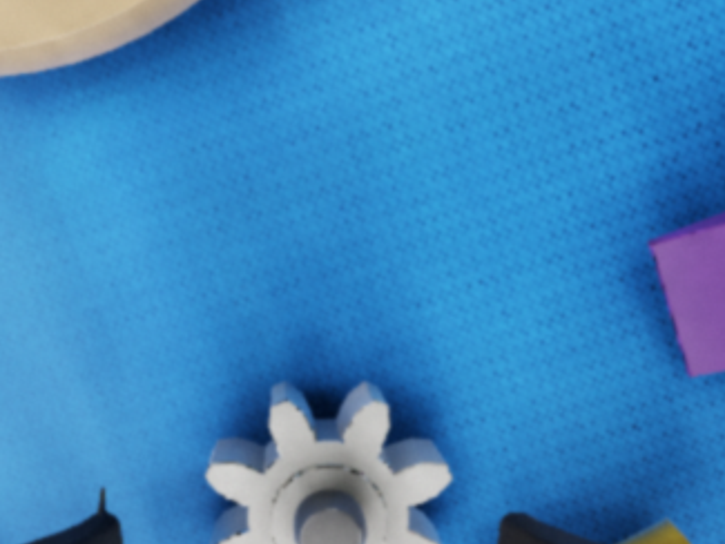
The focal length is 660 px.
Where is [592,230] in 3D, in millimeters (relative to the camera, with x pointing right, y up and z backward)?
(40, 7, -125)

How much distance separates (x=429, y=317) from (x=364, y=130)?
3.6 cm

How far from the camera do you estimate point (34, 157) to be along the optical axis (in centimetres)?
11.2

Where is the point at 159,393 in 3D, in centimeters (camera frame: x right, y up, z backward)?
(-3.8, -2.3, -11.8)

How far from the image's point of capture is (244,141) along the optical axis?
0.12 meters

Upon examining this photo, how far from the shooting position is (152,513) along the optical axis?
12.0cm

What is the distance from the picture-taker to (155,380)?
0.12 meters

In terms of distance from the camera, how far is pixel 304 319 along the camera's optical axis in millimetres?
120

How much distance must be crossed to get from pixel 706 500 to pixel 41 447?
12.6 cm

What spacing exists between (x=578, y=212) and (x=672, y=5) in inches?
1.48

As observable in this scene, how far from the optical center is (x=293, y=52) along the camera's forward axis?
116 millimetres

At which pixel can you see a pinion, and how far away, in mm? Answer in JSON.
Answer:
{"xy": [353, 520], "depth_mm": 104}

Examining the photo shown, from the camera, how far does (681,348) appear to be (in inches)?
4.95

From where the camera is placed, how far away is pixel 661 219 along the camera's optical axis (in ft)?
0.42

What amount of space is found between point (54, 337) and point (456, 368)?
7.4 centimetres
